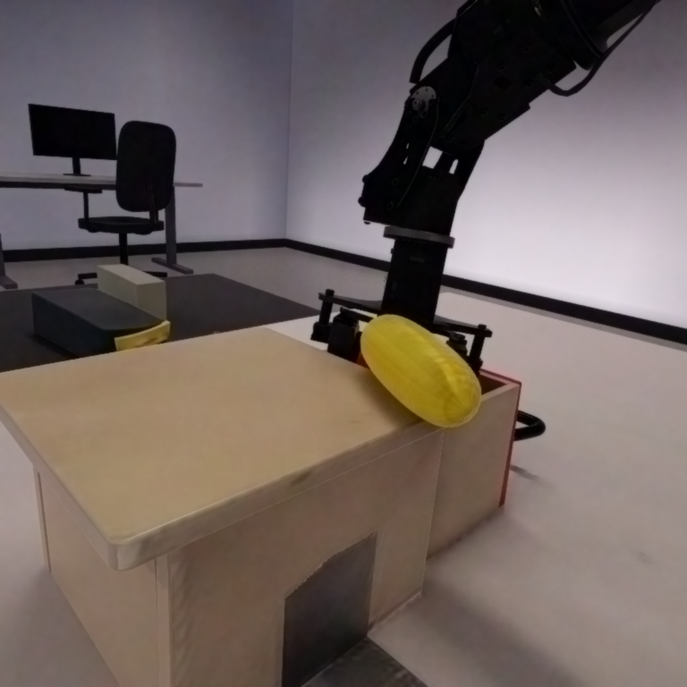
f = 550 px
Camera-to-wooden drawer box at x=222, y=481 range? 17.7 centimeters
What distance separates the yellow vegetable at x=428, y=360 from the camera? 21.7 centimeters
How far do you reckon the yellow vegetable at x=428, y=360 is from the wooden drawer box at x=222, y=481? 9.1 centimeters
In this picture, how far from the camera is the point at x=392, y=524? 24.2 centimeters
